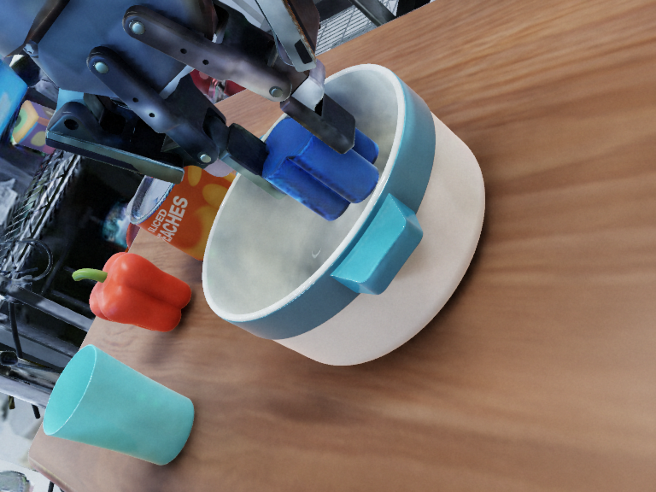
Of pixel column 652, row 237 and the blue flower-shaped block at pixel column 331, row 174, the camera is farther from the blue flower-shaped block at pixel column 331, row 174.
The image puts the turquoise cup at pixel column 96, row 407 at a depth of 34.4 centimeters.
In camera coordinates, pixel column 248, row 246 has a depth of 34.4 centimeters.
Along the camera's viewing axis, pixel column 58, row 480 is 48.3 centimeters out.
